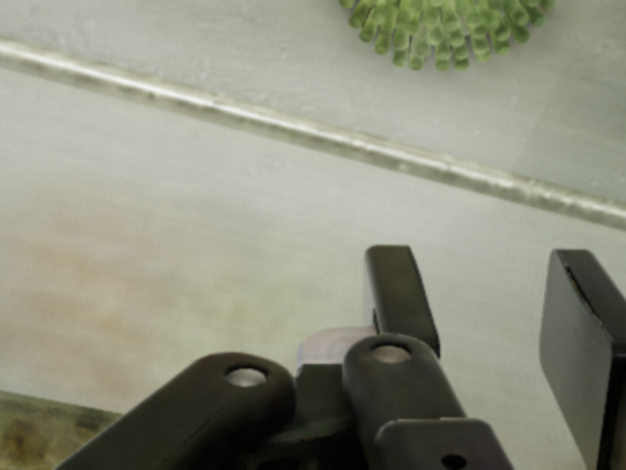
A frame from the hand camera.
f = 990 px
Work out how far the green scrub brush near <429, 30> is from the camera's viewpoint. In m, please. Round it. 0.30 meters.
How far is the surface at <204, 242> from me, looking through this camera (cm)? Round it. 30 centimeters.
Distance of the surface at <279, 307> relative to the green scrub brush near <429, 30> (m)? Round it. 0.10 meters.
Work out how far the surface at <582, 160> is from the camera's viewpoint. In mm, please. 368 millimeters.
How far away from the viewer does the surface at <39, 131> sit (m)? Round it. 0.31 meters.
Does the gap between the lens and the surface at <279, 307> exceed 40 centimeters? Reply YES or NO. NO.
